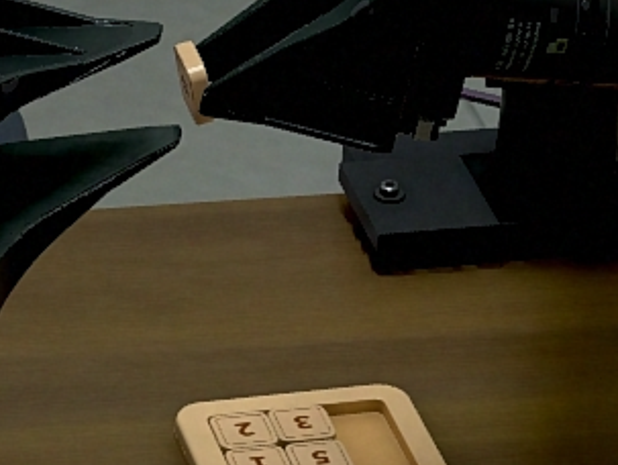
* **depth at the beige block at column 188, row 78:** 1.60 m
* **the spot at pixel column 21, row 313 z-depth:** 1.92 m
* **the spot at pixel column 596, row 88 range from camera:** 1.96 m
